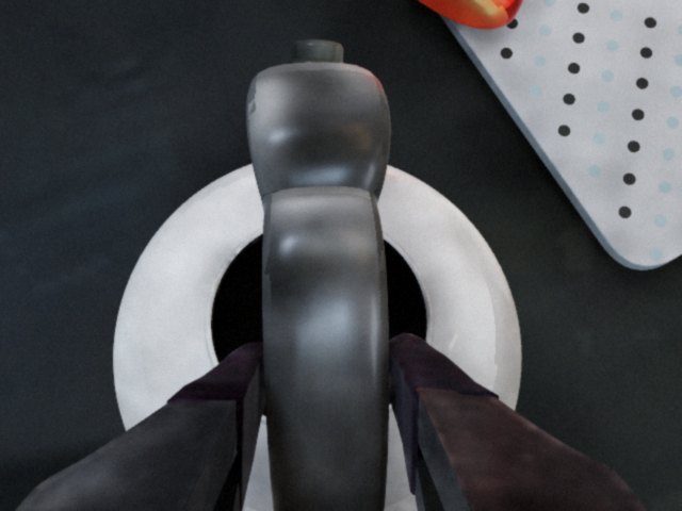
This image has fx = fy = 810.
> the spot at pixel column 651, row 182 or the spot at pixel column 310, row 356 nearer to camera
the spot at pixel column 310, row 356
> Which of the spot at pixel column 628, row 376 and the spot at pixel column 244, row 237 is at the greater distance from the camera?
the spot at pixel column 628, row 376
> If I'm looking through this camera, how far away is the spot at pixel column 330, row 44?
approx. 0.220 metres
> What's the distance to the spot at pixel column 520, row 285 from the camera position?
approx. 0.386 metres
> Can you tell how far the spot at pixel column 144, row 282 is from the camera?
approx. 0.213 metres
> Checking: how far is the spot at pixel column 310, row 356 from the spot at pixel column 651, row 182?
approx. 0.272 metres
